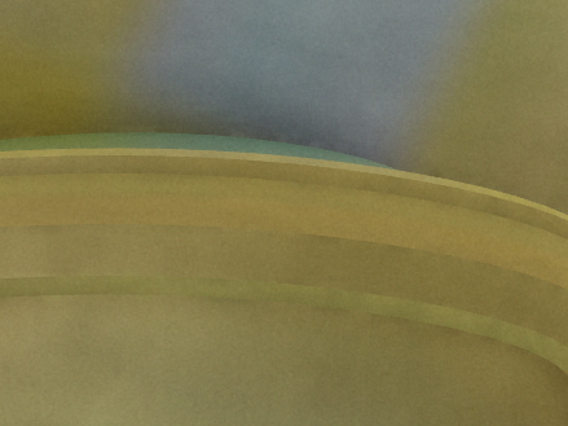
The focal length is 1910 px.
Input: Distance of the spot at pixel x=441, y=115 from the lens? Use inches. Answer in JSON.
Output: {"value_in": 6.9}
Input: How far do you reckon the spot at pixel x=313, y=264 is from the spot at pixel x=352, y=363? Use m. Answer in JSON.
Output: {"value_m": 0.007}
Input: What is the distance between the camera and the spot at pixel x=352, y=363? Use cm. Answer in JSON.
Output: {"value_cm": 11.2}
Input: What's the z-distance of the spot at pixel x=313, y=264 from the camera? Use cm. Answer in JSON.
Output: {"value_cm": 10.9}
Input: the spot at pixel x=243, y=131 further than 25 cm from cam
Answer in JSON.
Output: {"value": false}
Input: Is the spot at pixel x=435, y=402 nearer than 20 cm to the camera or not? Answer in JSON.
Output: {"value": true}
